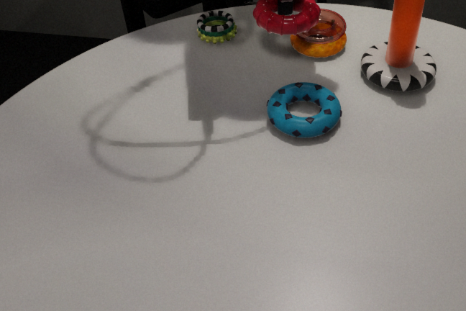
What's the minimum gripper opening that fits around the blue ring @ (294,93) in metres? Close to 0.094m.
Guess how far the small striped ring @ (213,29) is from the lens. [metres] It's roughly 0.790m from the lens.
Estimate the camera's range to the clear ring @ (336,19). [metres] Approximately 0.763m.
Find the depth of the yellow-orange ring @ (309,50). [metres] Its depth is about 0.750m.
